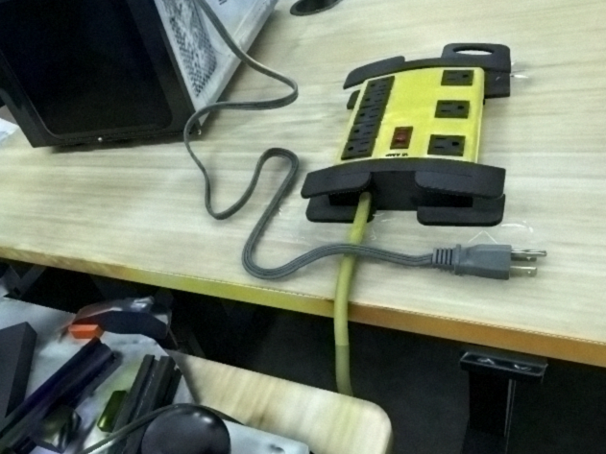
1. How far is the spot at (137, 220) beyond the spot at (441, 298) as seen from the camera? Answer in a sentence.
The spot at (137, 220) is farther by 6.0 inches.
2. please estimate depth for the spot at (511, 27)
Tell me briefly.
Roughly 27.7 inches from the viewpoint.
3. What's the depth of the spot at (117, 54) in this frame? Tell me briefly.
23.2 inches.
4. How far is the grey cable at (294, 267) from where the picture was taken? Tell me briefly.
Roughly 17.5 inches from the viewpoint.
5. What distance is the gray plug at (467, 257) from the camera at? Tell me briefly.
About 16.6 inches.
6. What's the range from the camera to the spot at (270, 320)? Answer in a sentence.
The spot at (270, 320) sits about 58.5 inches away.
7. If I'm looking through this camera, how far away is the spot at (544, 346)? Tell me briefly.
15.4 inches from the camera.
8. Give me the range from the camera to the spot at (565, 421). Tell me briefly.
Roughly 46.0 inches from the viewpoint.
